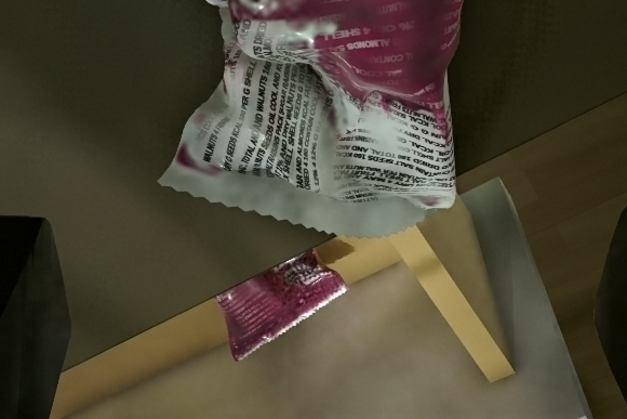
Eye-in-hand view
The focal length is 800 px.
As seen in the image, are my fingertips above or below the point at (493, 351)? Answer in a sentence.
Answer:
The fingertips appear above the point at (493, 351) in the image.
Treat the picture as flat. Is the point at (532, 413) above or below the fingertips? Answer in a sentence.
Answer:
In the picture, the point at (532, 413) is below the fingertips.
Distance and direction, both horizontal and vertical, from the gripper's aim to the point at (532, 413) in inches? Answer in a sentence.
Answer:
Translate 4in right and 8in down.
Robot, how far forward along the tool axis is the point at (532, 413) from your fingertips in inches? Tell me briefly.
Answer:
Estimated 5in.
